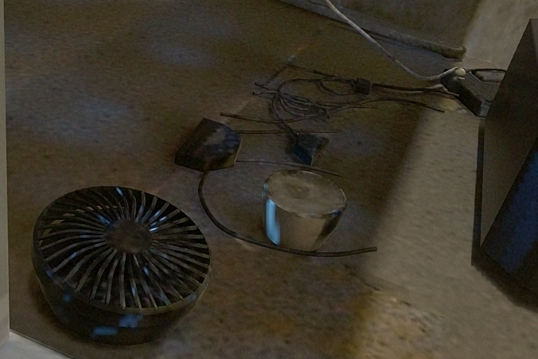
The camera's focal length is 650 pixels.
For the short tapered cylinder and the floor fan, whose distance to the camera is larger?
Answer: the short tapered cylinder
Is the floor fan's width under 300 millimetres?
Answer: yes
What does the short tapered cylinder measure across? Don't use digits.
Answer: one hundred twelve millimetres
